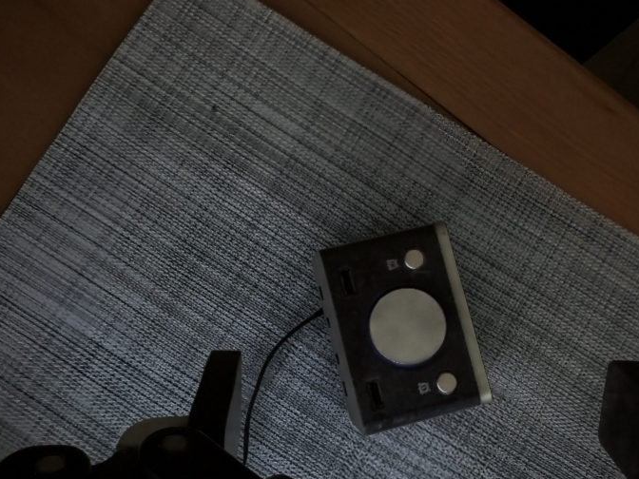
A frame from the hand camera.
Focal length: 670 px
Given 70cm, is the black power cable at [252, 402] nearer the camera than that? yes
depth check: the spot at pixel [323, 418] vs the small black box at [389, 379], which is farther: the spot at pixel [323, 418]
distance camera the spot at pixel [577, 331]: 41.7cm
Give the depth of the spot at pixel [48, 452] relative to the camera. 10.4cm
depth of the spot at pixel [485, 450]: 40.3cm
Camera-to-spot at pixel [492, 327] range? 41.3cm
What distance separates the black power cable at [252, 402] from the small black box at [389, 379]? 9.2cm
